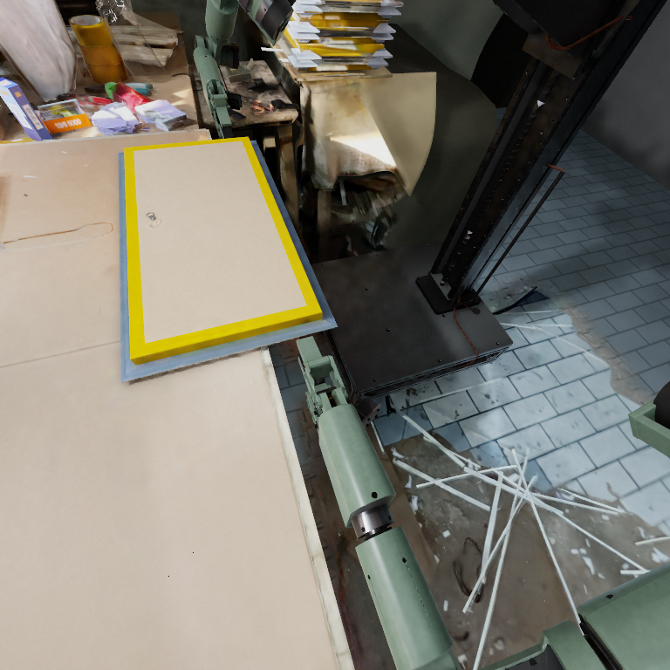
The distance from the camera to the white strips at (506, 530) exceeds that to the rectangular panel at (237, 246) by 563 mm.
Of the spot at pixel (460, 165) and the tan sheet at (359, 108), nearest the camera position is the tan sheet at (359, 108).
Of the spot at pixel (37, 44) and the spot at pixel (16, 438), the camera is farther from the spot at pixel (37, 44).
Of the pair the spot at pixel (577, 65) and the spot at pixel (26, 100), the one farther out is the spot at pixel (26, 100).
The straight-line distance between the white strips at (506, 530) and the rectangular panel at (237, 246) is 1218 mm.
The camera is separated from the spot at pixel (44, 330) by 418 mm.
Judging by eye, the spot at pixel (30, 414) is 359 mm from the camera.
